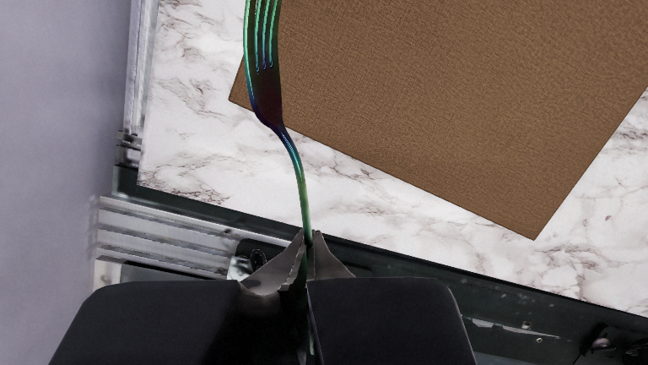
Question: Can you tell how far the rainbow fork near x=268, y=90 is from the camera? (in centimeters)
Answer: Approximately 8.8 cm.

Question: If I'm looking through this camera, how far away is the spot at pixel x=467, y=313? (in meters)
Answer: Depth: 0.413 m.

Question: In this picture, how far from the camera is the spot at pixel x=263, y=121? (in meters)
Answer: It's about 0.083 m away.

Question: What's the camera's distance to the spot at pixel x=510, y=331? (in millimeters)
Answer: Looks like 428 mm.

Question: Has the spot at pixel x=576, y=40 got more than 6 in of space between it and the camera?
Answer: yes

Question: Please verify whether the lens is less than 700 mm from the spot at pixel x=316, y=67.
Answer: yes

